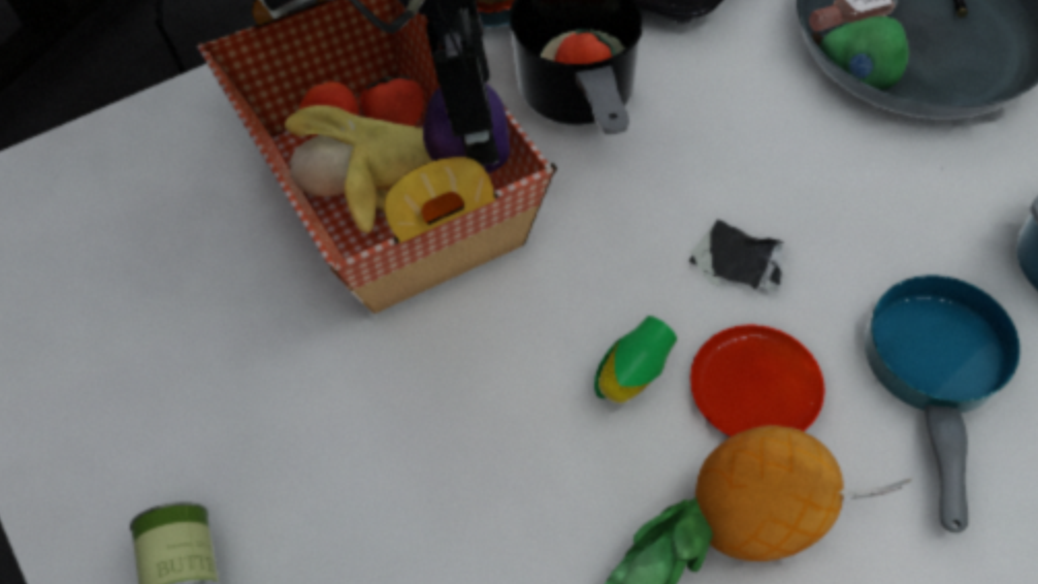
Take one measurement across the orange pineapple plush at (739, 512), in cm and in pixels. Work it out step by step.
Real size ~ 7.8 cm
Opposite edges: (705, 460), (770, 561)
Size in pixels = sqrt((770 - 705)**2 + (561 - 460)**2) = 120 px
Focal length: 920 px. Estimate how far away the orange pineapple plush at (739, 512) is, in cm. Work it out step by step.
Distance from the camera = focal length * real size / size in pixels = 920 * 7.8 / 120 = 59.8 cm
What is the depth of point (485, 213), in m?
0.68
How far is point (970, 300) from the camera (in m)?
0.73
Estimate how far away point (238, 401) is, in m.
0.69
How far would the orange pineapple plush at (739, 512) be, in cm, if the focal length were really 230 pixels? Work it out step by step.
Distance from the camera = focal length * real size / size in pixels = 230 * 7.8 / 120 = 14.9 cm
